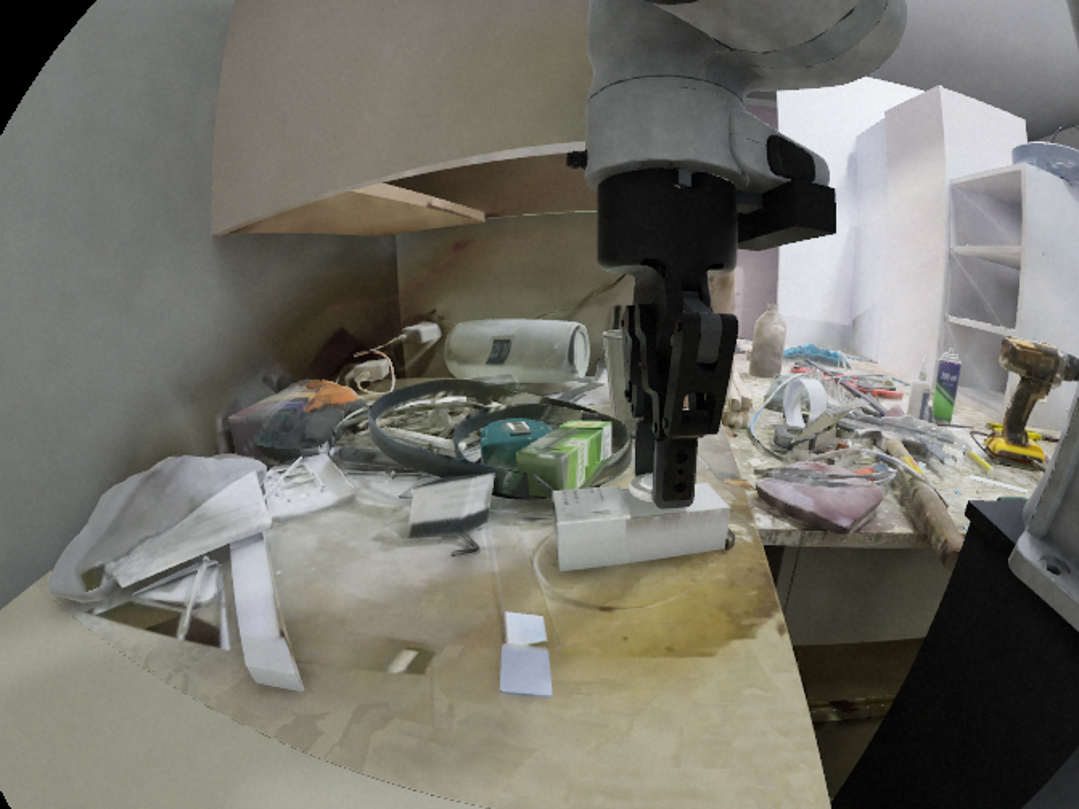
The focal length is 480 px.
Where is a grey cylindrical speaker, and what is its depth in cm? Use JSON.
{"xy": [563, 356], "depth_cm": 61.3}
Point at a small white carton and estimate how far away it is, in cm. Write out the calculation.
Location: (634, 523)
Edges: (554, 531), (729, 512)
Size in the image = √((729 - 554)² + (531 - 512)²) = 176 px
True size ≈ 10.2 cm
Depth = focal length · true size / size in the image = 480 · 10.2 / 176 = 27.8 cm
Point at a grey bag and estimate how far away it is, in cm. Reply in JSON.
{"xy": [147, 509], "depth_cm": 23.7}
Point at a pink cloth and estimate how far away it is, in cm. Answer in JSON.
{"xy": [841, 502], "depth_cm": 45.3}
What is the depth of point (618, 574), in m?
0.260
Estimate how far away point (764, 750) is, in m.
0.149
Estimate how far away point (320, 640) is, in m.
0.196
